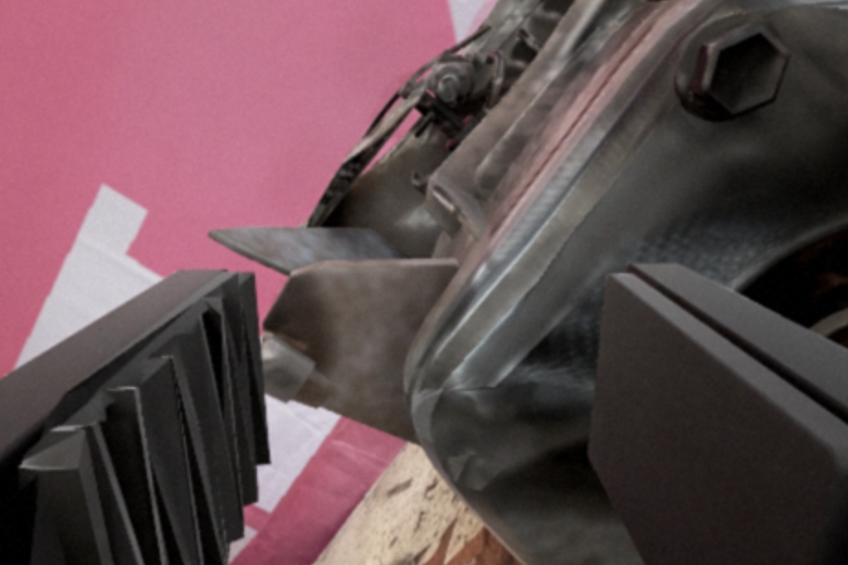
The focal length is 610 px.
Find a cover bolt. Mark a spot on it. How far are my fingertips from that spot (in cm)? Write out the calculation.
Where the fingertips would meet: at (428, 371), depth ≈ 8.3 cm
Cover bolt: at (746, 66), depth ≈ 8.7 cm
Forward = object depth − fingertip depth = 8.7 − 8.3 = 0.4 cm
Right of the fingertips ≈ 4.6 cm
Down from the fingertips ≈ -4.4 cm
Distance = √(forward² + right² + down²) = √(0.4² + 4.6² + (-4.4)²) = 6.4 cm
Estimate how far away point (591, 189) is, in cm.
10.7
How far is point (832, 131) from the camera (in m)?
0.093
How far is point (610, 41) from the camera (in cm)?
13.9
